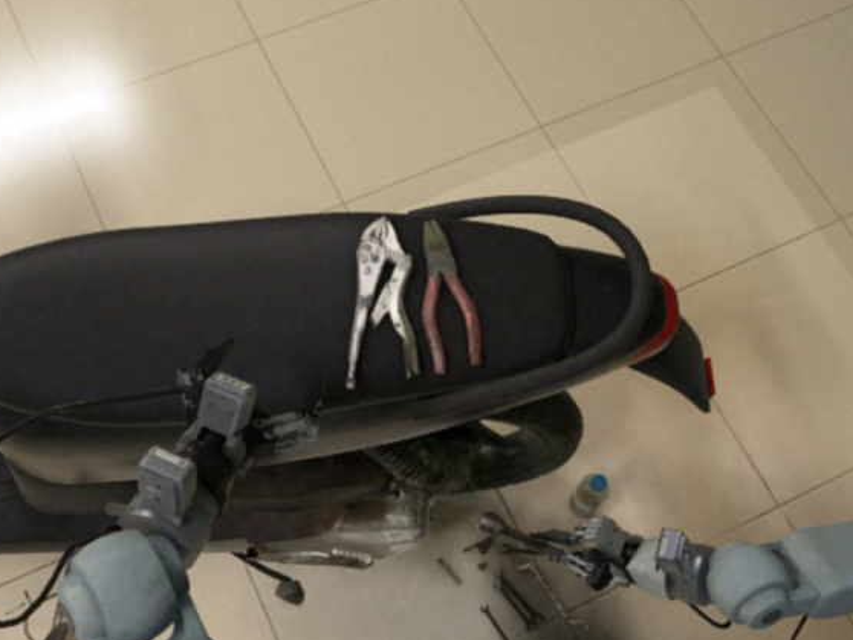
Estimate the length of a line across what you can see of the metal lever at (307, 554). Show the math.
Physical span ≈ 20.9 cm
Edges: (246, 550), (372, 560)
Span in pixels = √((372 − 246)² + (560 − 550)²) = 126 px
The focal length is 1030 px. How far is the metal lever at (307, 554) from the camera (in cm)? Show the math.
Depth = focal length × physical span ÷ span in pixels = 1030 × 20.9 ÷ 126 = 170.8 cm
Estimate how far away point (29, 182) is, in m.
2.268
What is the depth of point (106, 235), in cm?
134.6
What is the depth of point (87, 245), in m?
1.336
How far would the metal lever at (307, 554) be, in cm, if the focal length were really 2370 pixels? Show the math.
Depth = focal length × physical span ÷ span in pixels = 2370 × 20.9 ÷ 126 = 393.1 cm
